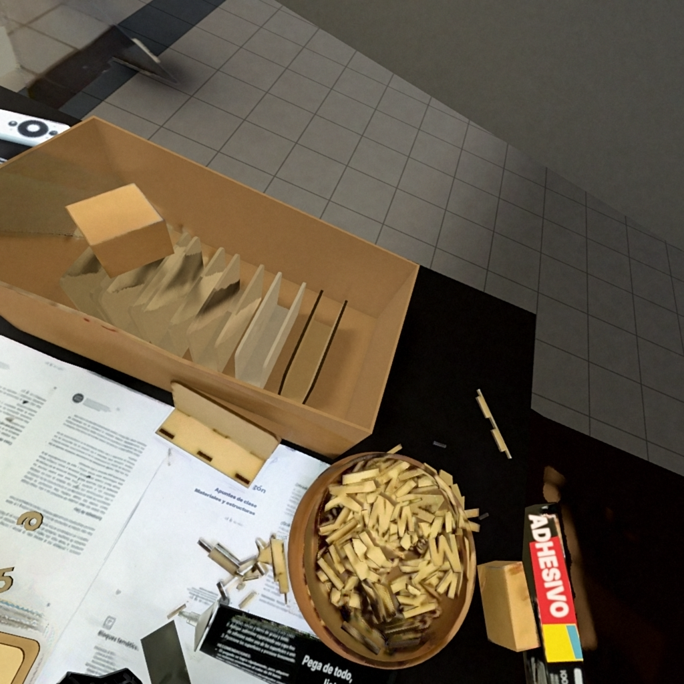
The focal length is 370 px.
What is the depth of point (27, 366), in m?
0.341
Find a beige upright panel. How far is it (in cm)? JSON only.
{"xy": [210, 326], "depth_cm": 37.1}
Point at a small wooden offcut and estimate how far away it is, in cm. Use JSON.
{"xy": [350, 503], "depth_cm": 32.7}
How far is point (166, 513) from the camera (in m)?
0.318
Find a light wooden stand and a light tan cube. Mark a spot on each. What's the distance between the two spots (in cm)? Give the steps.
Light wooden stand: at (232, 442), depth ≈ 35.2 cm
Light tan cube: at (113, 231), depth ≈ 29.3 cm
Gap across the image ≈ 19.7 cm
Depth gap = 35.2 - 29.3 = 5.9 cm
Distance = sqrt(gap across the image^2 + depth gap^2) = sqrt(19.7^2 + 5.9^2) = 20.6 cm
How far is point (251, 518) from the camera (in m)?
0.331
